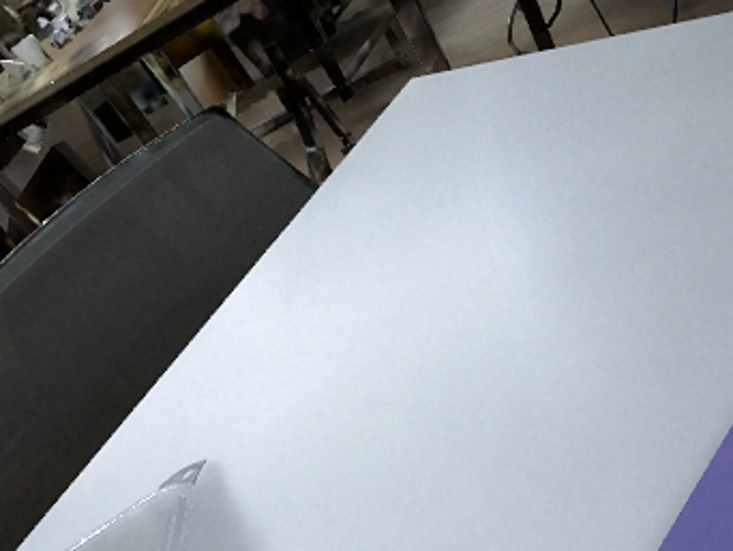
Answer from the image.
* **relative depth the surface at <170, 31> wrt the surface at <262, 532>:** 108.6 centimeters.
* **depth of the surface at <500, 380>:** 40.8 centimeters.
* **camera range to the surface at <721, 412>:** 33.5 centimeters.
* **the surface at <451, 470> camera depth:** 37.8 centimeters.
* **range to the surface at <650, 440>:** 34.1 centimeters.
* **range the surface at <170, 31> to the surface at <451, 470>:** 133.3 centimeters.
* **the surface at <526, 63> depth from viewpoint:** 67.5 centimeters.
